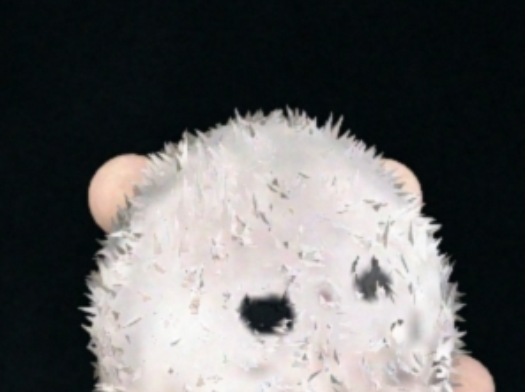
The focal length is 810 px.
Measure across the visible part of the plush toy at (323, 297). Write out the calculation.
True span: about 6.7 cm
Opposite edges: (88, 297), (457, 297)
Span in pixels = 457 - 88 = 369 px
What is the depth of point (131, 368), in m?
0.135
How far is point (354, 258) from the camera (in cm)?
14.1
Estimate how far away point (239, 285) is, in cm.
13.5
